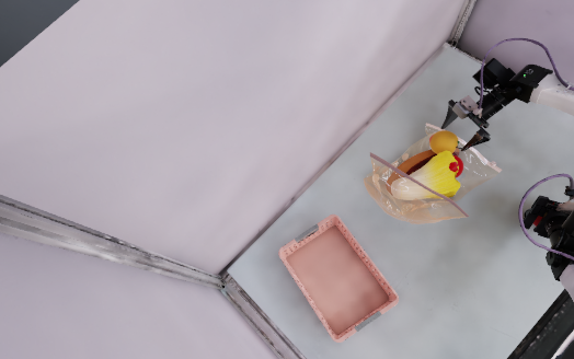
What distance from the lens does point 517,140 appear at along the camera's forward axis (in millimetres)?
1200

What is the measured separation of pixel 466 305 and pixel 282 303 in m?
0.513

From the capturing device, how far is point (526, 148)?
46.79 inches

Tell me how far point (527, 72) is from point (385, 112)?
1.394 feet

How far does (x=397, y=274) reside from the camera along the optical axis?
1.099 metres

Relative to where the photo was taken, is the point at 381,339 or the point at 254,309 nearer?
the point at 381,339

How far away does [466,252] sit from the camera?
110.0 cm

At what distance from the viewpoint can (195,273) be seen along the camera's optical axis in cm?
92.7

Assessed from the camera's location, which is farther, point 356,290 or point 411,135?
point 411,135

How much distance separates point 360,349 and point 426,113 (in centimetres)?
78.0

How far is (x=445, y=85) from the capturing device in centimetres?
129.6

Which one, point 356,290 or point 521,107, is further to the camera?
point 521,107

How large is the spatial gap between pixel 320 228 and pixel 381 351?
37.6cm

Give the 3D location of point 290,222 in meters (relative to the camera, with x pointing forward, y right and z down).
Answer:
(1.188, 0.010, 0.141)

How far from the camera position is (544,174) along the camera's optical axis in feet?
3.787

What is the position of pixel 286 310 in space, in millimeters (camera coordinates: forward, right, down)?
(1096, -4, 393)

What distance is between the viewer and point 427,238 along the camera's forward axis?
112.6cm

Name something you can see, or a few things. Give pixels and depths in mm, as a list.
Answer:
- translucent plastic bag (427, 204): 863 mm
- orange fake fruit (440, 143): 1126 mm
- pink plastic basket (325, 273): 1118 mm
